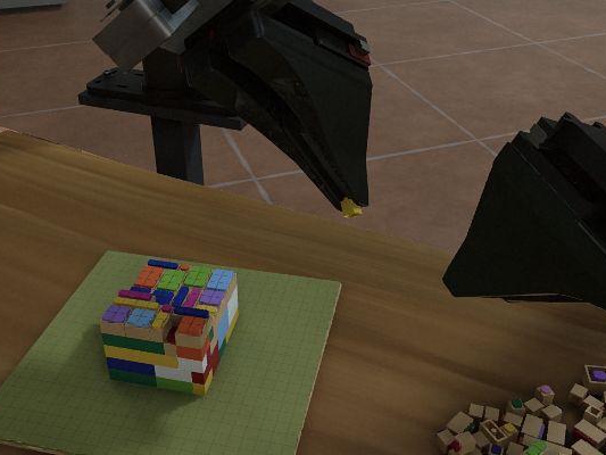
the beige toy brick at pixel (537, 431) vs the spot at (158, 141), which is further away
The spot at (158, 141)

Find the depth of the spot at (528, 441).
408 mm

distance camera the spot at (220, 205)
644 mm

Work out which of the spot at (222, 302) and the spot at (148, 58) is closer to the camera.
The spot at (222, 302)

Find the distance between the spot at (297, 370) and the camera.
461 mm

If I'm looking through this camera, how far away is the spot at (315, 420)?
431 mm

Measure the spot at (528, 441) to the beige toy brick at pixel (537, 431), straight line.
11 mm

